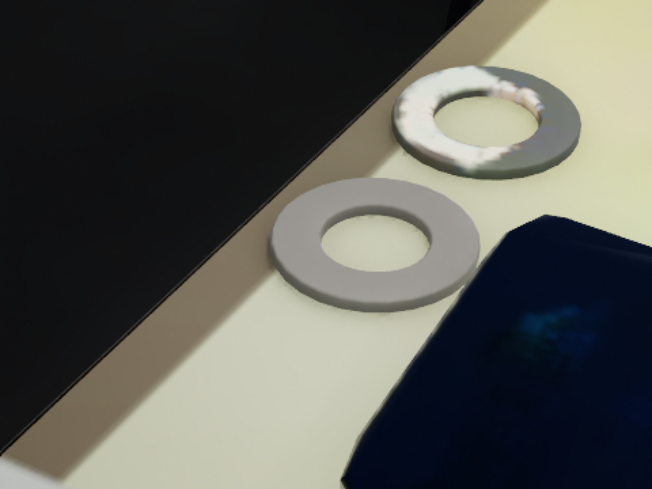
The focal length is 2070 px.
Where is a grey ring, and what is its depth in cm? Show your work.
Location: (450, 257)
Edges: (270, 245), (480, 245)
Size in pixels = 480 - 270 = 210 px
True size ~ 5.8 cm
Distance = focal length * true size / size in pixels = 2070 * 5.8 / 210 = 57.2 cm
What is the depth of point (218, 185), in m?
1.89
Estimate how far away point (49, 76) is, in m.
2.01
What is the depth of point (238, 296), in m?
0.56
